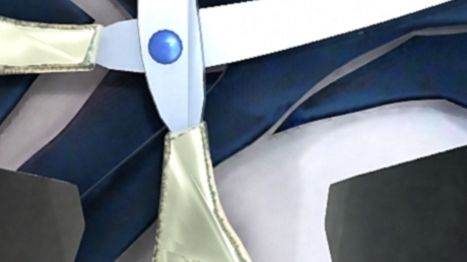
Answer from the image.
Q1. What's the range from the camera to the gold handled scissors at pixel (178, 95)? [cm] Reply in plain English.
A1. The estimated depth of the gold handled scissors at pixel (178, 95) from the camera is 14.8 centimetres.

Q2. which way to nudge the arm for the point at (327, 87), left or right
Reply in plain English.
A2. To bring the tool in line with the point at (327, 87), nudge it right.

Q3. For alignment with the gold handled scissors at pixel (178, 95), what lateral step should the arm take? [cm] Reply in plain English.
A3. Lining my fingers up with the gold handled scissors at pixel (178, 95) takes a sideways move of 0.9 centimetres to the left.

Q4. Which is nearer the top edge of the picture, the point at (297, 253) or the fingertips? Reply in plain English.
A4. The fingertips are closer to the top edge than the point at (297, 253).

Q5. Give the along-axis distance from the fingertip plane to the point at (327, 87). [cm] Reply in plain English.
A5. The forward offset of the point at (327, 87) from the gripper's fingertips along the tool axis is 6.2 centimetres.

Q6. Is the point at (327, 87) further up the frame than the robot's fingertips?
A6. Yes.

